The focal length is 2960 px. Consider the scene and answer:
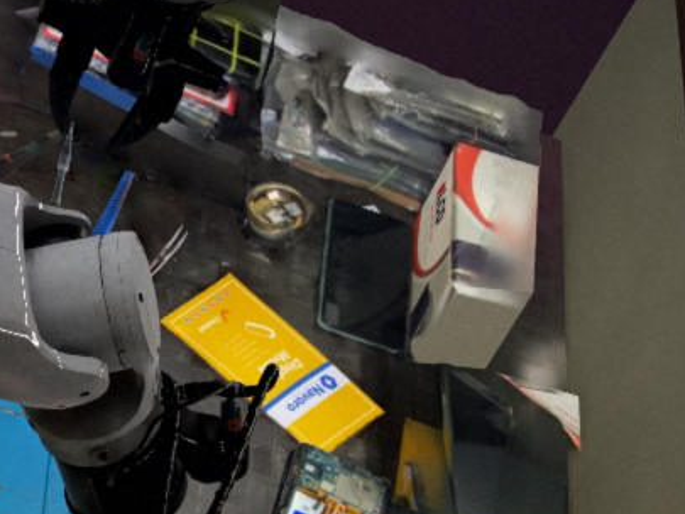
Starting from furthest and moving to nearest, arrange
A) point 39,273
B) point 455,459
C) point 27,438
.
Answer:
point 455,459, point 27,438, point 39,273

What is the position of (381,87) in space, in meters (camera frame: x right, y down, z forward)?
(0.033, -0.143, 2.489)

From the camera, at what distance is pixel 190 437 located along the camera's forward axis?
1.726 meters

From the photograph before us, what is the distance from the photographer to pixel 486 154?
2.476 m

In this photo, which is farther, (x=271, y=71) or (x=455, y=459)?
(x=271, y=71)

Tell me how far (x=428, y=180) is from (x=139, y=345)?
3.017ft

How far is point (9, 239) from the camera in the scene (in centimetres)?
158.3

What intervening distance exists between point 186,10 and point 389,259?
14.69 inches

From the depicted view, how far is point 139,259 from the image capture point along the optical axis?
5.376 feet

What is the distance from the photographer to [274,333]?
2.335 m

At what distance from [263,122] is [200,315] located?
0.794ft

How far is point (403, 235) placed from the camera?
98.12 inches

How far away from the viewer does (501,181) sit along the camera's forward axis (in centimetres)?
245.7

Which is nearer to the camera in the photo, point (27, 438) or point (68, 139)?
point (27, 438)

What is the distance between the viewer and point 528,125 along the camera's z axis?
98.72 inches

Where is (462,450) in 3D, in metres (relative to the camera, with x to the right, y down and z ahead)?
(0.094, 0.152, 2.314)

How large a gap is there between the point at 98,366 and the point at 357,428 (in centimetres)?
70.2

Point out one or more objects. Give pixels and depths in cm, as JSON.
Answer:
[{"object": "black phone", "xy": [357, 266], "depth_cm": 243.9}]
